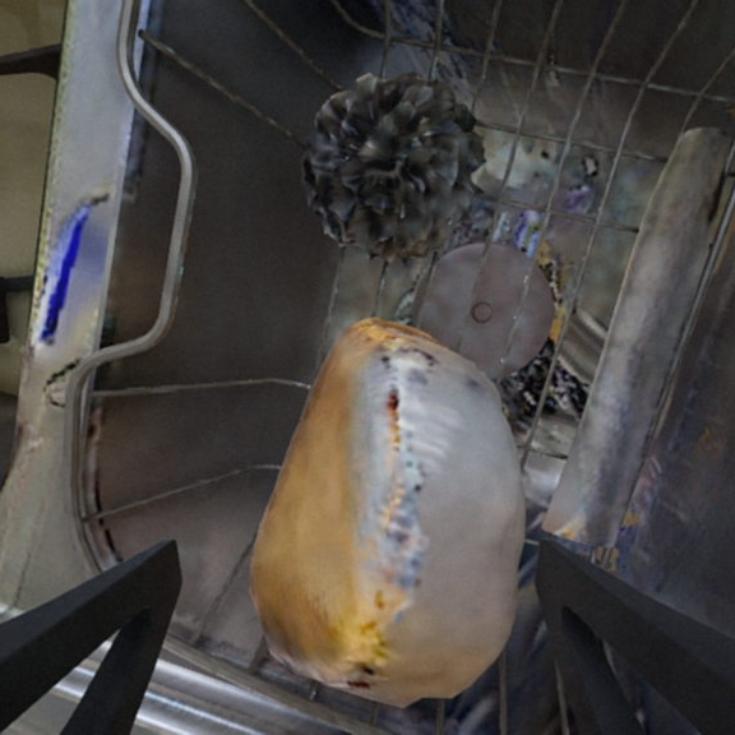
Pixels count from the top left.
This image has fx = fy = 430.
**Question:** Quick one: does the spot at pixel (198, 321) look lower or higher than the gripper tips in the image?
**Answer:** higher

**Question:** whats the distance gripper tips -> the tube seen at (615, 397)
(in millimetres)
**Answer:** approx. 148 mm

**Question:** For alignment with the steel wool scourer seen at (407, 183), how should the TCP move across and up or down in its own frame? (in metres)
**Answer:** 0.02 m right, 0.10 m up

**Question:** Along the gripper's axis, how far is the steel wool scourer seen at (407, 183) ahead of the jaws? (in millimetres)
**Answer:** approx. 106 mm

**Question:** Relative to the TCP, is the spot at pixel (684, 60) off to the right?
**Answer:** yes

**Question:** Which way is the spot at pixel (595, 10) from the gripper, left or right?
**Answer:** right

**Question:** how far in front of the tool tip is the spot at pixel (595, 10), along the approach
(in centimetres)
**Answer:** approx. 15 cm

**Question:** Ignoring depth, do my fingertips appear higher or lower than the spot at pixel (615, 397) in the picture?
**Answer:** lower

